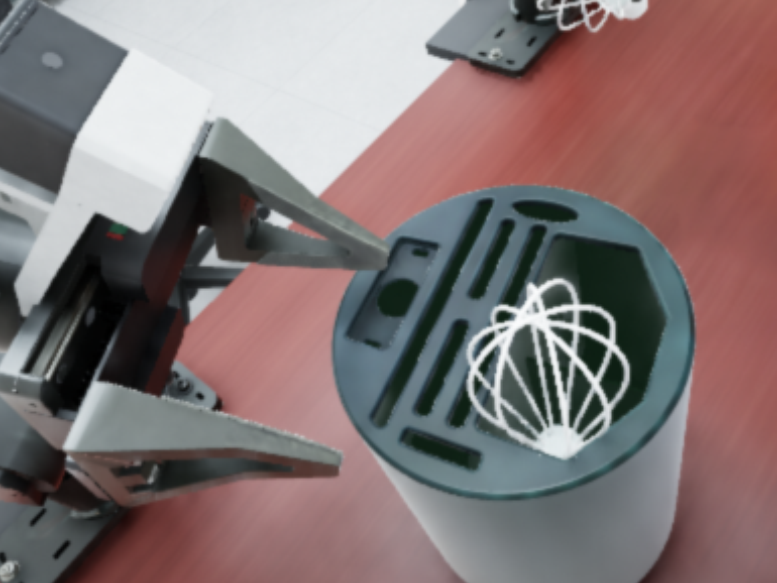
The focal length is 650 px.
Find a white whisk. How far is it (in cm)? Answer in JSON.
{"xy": [558, 442], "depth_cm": 28.7}
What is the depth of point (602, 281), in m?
0.342
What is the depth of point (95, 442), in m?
0.176
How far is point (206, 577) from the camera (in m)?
0.458
